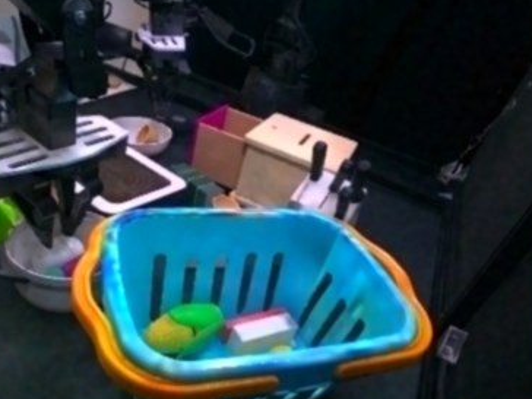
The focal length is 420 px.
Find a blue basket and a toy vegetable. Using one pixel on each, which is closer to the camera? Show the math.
Blue basket: pixel (402, 322), depth: about 33.4 cm
Toy vegetable: pixel (195, 317), depth: about 39.7 cm
Compare the depths: 33.4 < 39.7
Closer to the camera: blue basket
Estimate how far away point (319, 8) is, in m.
0.970
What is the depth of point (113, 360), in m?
0.251
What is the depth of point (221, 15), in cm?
101.6
